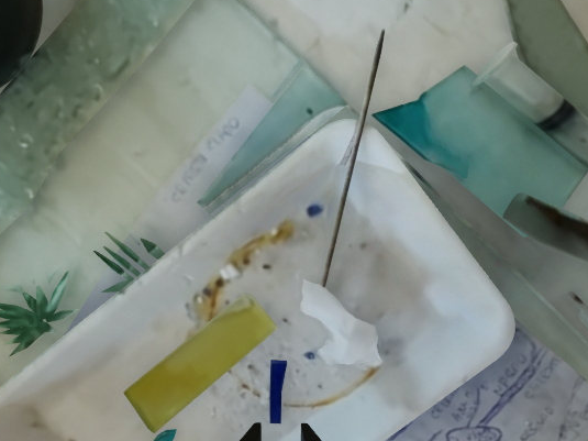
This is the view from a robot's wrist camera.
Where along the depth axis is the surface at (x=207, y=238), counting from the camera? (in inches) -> That's 6.2 in.
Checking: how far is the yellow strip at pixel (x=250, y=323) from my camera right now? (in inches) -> It's roughly 6.6 in from the lens.
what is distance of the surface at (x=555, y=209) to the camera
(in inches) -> Around 6.5 in.
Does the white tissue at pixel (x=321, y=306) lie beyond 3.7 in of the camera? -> yes
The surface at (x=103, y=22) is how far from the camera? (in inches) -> It's 6.4 in away.
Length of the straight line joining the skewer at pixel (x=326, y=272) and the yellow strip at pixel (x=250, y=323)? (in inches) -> Close to 2.0 in.
